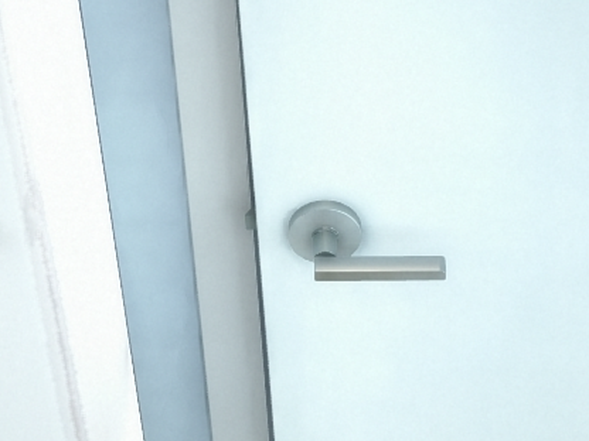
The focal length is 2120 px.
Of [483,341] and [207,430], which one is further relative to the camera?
[207,430]

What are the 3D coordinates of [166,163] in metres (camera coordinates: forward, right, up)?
(1.954, -0.118, 0.053)

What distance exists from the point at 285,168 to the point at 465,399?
13.34 inches

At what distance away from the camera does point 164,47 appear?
1.87 m

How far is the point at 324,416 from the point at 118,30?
0.47 meters

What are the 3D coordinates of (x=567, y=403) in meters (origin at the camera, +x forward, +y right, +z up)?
(2.083, 0.267, -0.180)

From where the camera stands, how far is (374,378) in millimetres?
2062

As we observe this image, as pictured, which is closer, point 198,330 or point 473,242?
point 473,242

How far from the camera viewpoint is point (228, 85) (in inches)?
74.26

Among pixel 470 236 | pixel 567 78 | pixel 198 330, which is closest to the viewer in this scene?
pixel 567 78

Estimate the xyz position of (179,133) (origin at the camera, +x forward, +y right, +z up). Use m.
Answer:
(1.930, -0.105, 0.079)

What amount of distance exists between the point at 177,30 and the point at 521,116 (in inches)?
12.15

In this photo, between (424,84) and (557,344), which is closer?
(424,84)

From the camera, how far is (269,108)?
1.85 meters

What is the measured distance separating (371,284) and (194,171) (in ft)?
0.65

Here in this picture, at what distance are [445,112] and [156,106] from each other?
26.3 cm

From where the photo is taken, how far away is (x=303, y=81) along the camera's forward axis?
183.0 cm

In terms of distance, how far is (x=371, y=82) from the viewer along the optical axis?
183.0cm

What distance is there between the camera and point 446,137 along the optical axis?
186.8cm

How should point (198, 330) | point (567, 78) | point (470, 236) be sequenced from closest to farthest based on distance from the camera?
point (567, 78) < point (470, 236) < point (198, 330)

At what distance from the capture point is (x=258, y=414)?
84.94 inches

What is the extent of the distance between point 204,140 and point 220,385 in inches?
12.35

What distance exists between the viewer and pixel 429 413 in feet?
6.87
